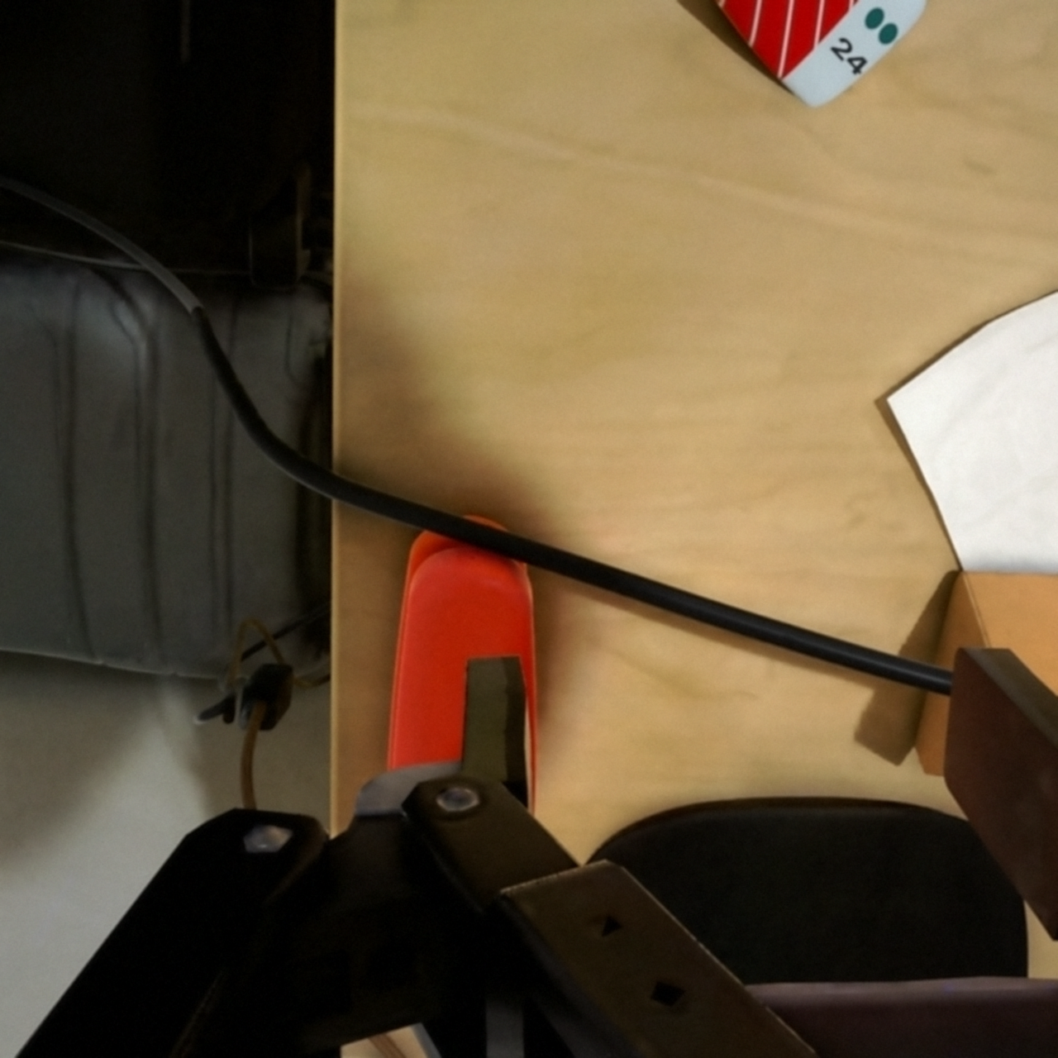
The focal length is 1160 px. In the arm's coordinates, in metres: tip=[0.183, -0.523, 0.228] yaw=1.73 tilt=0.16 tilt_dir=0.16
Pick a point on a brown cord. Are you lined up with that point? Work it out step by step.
Brown cord: at (256, 712)
Spot straight below the gripper: (620, 362)
Offset right in the image ≈ -0.150 m
Offset up in the image ≈ -0.223 m
Image right, in the arm's axes = (cos(yaw), sin(yaw)) = (cos(1.73), sin(1.73)) = (-0.159, 0.987)
Image up, in the arm's axes = (-sin(yaw), cos(yaw)) = (-0.987, -0.159)
Move = offset right × image right + offset up × image up = -0.150 × (-0.159, 0.987) + (-0.223) × (-0.987, -0.159) = (0.244, -0.113) m
Goal = tip + move = (0.183, -0.523) + (0.244, -0.113) = (0.427, -0.636) m
Length of the move = √(0.244² + (-0.113)²) = 0.269 m
Lined up (within 0.02 m)? 0.269 ≥ 0.02, so no
